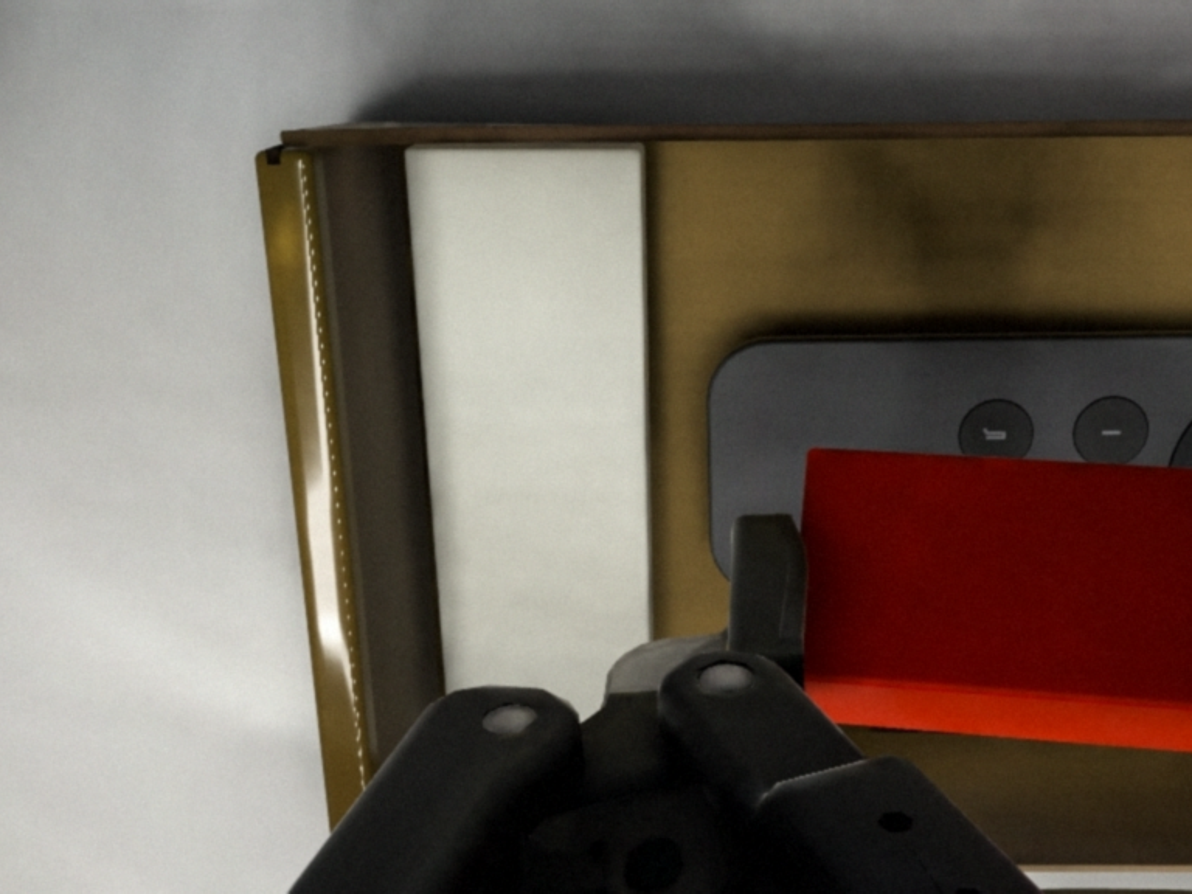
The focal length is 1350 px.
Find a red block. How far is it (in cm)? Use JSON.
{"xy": [1175, 595], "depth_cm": 15.3}
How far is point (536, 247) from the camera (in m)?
0.221
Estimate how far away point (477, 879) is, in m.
0.098
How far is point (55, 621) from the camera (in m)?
0.259
